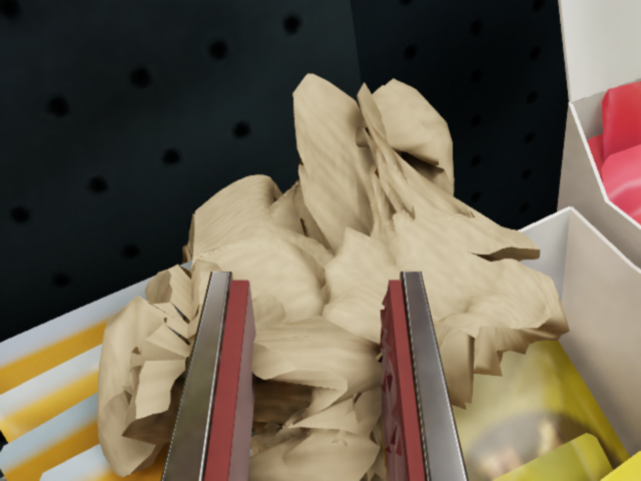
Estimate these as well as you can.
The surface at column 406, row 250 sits 0.15 metres from the camera.
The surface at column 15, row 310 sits 0.21 metres from the camera.
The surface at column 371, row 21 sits 0.22 metres from the camera.
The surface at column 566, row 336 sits 0.21 metres from the camera.
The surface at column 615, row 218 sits 0.17 metres from the camera.
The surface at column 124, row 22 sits 0.18 metres from the camera.
